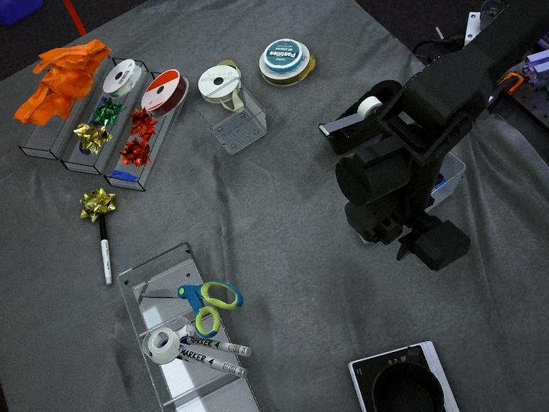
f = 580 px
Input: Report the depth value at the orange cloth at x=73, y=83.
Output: Close to 104.6 cm.
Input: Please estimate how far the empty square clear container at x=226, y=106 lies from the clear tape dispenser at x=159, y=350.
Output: 47.6 cm
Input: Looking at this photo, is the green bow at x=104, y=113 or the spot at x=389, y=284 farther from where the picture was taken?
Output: The farther one is the green bow at x=104, y=113.
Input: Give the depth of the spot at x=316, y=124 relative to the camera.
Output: 106.7 cm from the camera.
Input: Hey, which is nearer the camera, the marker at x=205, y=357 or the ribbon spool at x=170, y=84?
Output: I'd say the marker.
